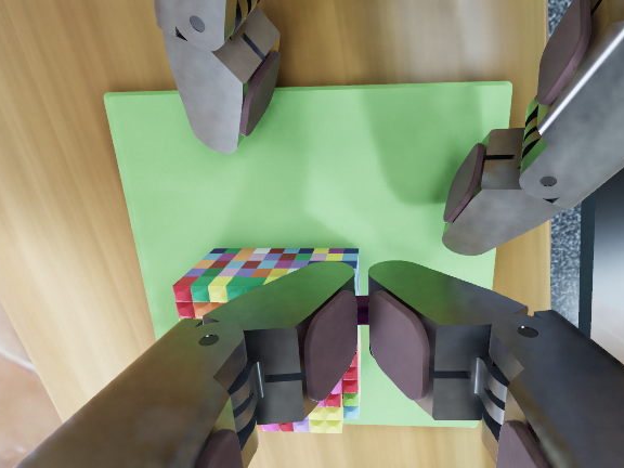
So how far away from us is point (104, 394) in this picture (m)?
Looks like 0.086 meters.
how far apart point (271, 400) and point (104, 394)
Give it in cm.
I'd say 4.5 centimeters.
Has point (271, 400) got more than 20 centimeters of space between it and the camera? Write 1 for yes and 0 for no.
0
